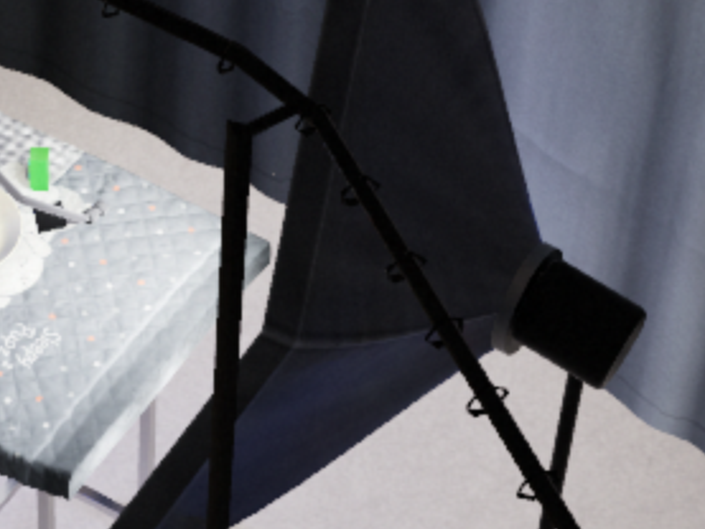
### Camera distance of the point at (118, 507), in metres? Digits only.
5.04

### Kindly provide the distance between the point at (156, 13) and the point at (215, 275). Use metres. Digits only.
1.84

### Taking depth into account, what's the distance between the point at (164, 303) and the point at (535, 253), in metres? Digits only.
0.71

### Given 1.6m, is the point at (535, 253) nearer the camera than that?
No.

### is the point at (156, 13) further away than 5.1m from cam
No.

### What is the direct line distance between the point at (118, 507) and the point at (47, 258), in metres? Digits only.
0.70

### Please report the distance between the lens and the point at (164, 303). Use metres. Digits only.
4.43

